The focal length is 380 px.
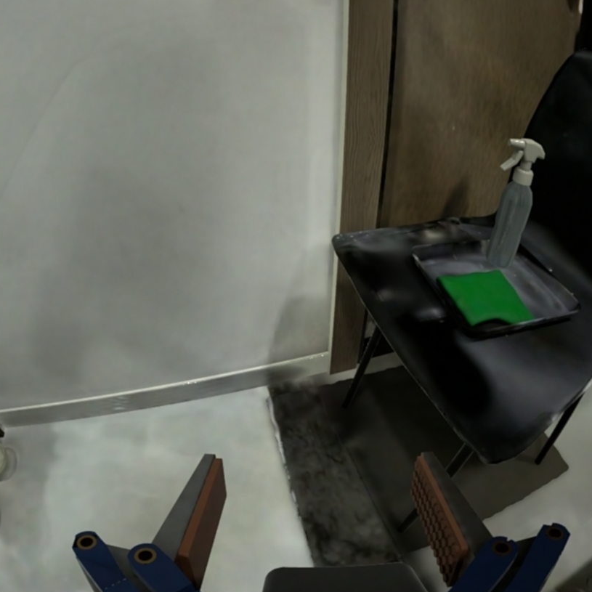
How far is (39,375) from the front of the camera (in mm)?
726

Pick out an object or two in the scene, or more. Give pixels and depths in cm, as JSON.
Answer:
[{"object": "green cloth", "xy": [496, 296], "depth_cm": 45.7}, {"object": "clear spray bottle", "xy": [511, 232], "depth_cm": 49.0}]

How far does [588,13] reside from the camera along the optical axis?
83.8 centimetres

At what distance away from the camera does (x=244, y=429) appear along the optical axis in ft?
2.749

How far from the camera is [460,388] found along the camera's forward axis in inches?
14.52

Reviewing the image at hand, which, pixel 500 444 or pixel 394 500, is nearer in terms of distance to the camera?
pixel 500 444

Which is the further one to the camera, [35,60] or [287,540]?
[287,540]

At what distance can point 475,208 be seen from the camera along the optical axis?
909mm

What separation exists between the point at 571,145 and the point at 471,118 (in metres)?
0.267

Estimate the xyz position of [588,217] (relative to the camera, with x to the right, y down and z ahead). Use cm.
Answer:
(50.6, -13.6, 50.3)

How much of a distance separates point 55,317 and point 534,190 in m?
0.981

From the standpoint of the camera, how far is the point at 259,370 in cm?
89.5

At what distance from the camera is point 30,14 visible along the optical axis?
1.084ft

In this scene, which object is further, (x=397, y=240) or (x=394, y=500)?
(x=394, y=500)

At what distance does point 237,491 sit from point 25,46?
2.922 feet

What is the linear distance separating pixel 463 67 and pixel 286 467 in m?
0.939

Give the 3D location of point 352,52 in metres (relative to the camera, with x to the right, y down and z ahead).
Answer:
(0.085, -0.374, 0.490)

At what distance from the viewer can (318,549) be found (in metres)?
0.608
